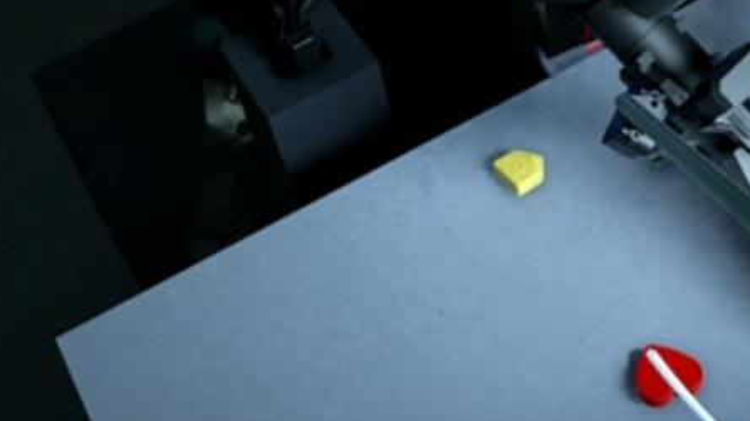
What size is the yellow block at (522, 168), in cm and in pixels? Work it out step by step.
Real size ≈ 4.5 cm
Endpoints: (503, 181), (541, 156)
Apparent size = √((541 - 503)² + (181 - 156)²) = 45 px
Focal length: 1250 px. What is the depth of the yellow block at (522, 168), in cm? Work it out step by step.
Depth = focal length × real size / apparent size = 1250 × 4.5 / 45 = 125.0 cm
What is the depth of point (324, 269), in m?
1.245
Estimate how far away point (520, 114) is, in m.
1.307
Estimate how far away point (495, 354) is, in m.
1.148
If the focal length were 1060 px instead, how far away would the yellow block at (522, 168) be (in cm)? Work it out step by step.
Depth = focal length × real size / apparent size = 1060 × 4.5 / 45 = 106.0 cm
